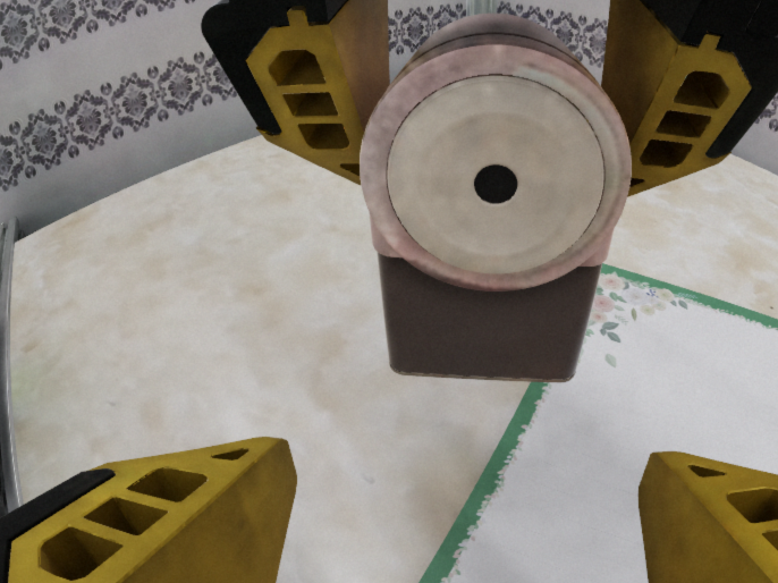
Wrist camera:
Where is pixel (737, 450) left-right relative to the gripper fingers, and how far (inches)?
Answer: Right by 5.2 inches.
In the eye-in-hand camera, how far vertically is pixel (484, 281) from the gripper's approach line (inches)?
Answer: Up by 1.0 inches.
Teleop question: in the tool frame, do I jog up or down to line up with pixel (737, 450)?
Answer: Down.
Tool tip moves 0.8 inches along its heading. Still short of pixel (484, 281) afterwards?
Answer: Yep.
